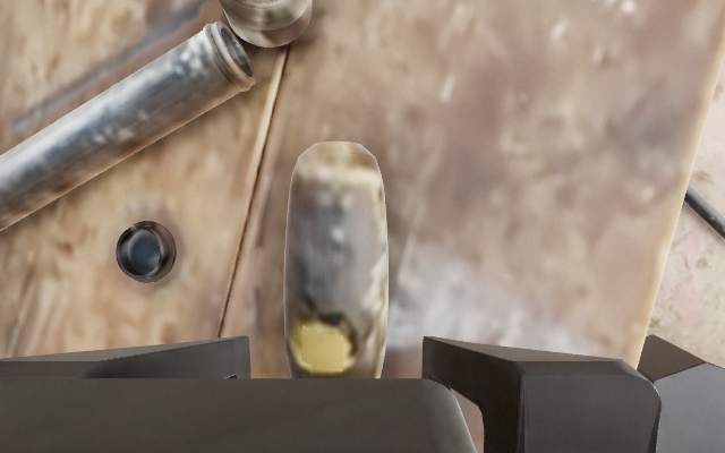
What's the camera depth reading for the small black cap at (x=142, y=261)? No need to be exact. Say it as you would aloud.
eighteen centimetres
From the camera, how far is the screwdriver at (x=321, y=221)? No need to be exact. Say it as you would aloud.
thirteen centimetres
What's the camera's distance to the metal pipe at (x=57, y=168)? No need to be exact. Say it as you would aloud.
seventeen centimetres
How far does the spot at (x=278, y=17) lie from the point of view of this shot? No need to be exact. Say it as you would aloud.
fifteen centimetres
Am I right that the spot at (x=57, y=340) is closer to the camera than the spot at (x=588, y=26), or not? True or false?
false
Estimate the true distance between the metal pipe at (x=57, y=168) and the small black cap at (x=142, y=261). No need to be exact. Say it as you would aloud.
five centimetres
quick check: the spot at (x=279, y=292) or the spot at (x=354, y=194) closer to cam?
the spot at (x=354, y=194)
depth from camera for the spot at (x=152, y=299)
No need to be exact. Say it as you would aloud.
eighteen centimetres
